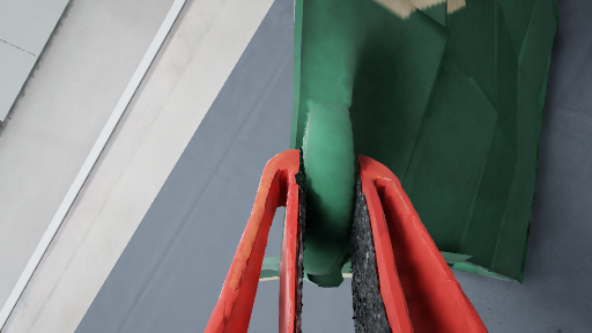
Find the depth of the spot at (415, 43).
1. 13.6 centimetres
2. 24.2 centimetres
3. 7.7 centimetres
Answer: 1.
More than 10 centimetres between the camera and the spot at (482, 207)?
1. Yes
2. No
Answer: 1.
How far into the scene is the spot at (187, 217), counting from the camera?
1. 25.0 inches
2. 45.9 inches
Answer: 1.
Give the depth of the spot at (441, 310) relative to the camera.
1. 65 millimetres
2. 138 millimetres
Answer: 1.
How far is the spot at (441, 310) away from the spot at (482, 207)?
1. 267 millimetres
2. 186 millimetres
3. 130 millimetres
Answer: 2.
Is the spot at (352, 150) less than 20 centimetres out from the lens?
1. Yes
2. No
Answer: 1.
